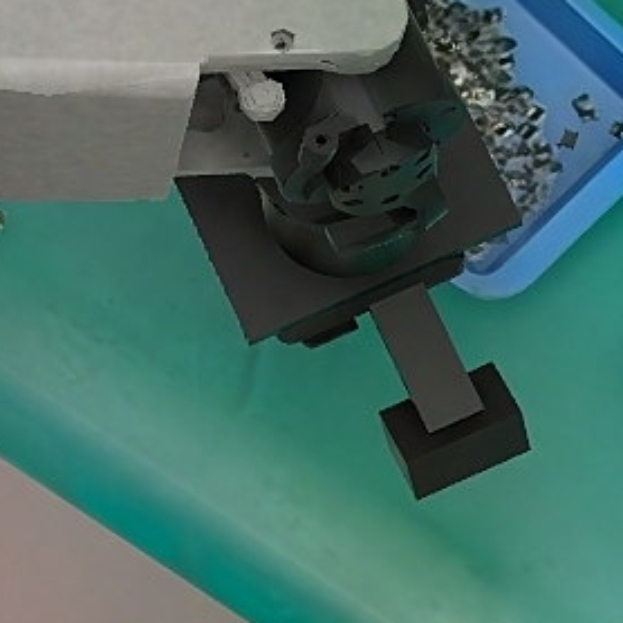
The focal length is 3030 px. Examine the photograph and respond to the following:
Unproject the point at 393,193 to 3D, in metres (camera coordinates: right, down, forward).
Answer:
(0.025, -0.036, 0.917)

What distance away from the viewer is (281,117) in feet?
2.946

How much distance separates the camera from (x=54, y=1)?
863mm

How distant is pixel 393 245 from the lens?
1.006 metres

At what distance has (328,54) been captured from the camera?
87.2 cm

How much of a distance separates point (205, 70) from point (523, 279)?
0.931 ft

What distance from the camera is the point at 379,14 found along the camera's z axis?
0.877 m

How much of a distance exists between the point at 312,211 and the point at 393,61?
8.8 cm

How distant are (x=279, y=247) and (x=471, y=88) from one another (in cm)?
16.2

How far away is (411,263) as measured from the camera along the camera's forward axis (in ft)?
3.368

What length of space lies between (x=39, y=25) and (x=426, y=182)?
13.8 centimetres

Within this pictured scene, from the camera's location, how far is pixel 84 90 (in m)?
0.860

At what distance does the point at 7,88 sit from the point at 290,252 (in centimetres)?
18.7

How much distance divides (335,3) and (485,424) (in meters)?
0.183

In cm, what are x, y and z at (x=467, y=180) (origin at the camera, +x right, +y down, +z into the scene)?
(5.3, -4.5, 103.4)

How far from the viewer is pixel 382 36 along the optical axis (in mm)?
874

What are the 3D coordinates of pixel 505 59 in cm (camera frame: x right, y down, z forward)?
(7.4, -9.7, 116.5)

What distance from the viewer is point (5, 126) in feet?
2.891
